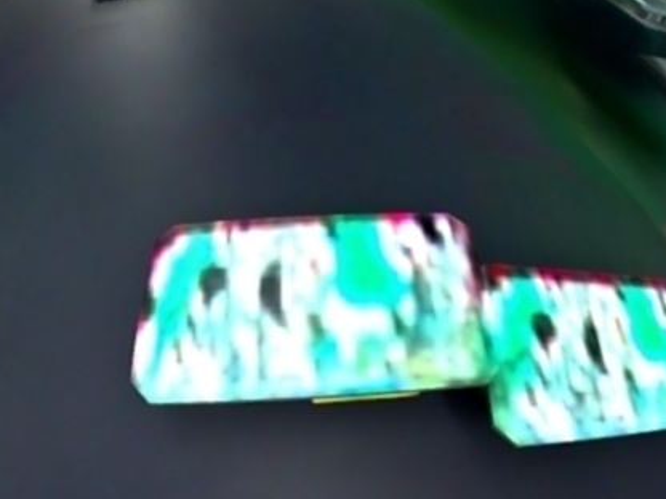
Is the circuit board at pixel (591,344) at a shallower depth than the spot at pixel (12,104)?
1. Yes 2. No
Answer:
1
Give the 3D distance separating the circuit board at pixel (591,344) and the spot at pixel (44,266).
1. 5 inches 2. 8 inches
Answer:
1
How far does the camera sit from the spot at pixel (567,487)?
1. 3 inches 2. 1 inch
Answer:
1
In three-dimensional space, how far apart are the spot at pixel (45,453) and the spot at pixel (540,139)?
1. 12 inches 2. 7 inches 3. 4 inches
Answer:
2
